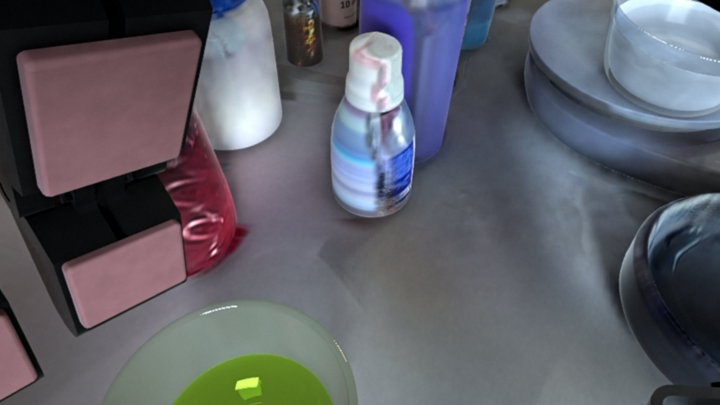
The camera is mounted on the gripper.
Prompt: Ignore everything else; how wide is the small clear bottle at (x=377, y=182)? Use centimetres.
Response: 3.8 cm.

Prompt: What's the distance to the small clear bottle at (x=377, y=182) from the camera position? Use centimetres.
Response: 21.0 cm.

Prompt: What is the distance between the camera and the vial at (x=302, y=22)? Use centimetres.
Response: 28.1 cm.

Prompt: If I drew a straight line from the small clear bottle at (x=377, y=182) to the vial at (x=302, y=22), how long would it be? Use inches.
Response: 5.2 in.

